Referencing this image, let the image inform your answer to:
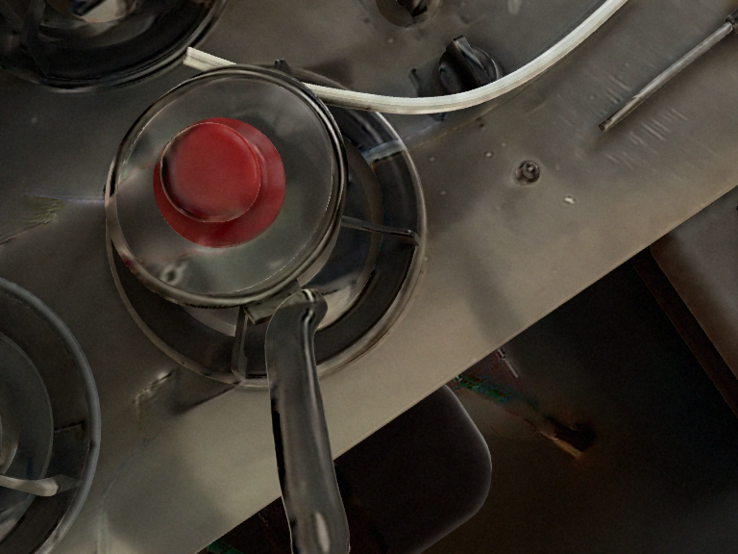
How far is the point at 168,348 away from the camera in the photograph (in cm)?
44.6

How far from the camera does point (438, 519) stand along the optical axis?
3.121 ft

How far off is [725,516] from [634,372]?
30.5 cm

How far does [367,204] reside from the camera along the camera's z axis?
0.475m

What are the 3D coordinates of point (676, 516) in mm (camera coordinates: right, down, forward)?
(561, 438, 1346)

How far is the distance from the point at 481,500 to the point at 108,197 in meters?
0.785

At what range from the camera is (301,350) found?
1.051 ft

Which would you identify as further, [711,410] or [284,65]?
[711,410]

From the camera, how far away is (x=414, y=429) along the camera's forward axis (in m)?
0.960

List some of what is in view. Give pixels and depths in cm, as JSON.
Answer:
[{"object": "long white tubing", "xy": [348, 102], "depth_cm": 38.7}, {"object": "saucepan", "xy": [294, 367], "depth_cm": 31.7}, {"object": "grate", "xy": [326, 346], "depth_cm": 44.6}]

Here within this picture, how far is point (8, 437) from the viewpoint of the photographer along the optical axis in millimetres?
448

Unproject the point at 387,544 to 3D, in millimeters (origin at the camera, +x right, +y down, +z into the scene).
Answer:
(24, 342, 942)

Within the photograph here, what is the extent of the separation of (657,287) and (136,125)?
1.138 metres

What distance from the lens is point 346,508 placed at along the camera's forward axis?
936 mm

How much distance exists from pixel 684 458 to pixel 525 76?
3.714ft

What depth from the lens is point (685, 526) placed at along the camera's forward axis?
1345 mm

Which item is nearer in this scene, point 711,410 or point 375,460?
point 375,460

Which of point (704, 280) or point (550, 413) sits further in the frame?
point (550, 413)
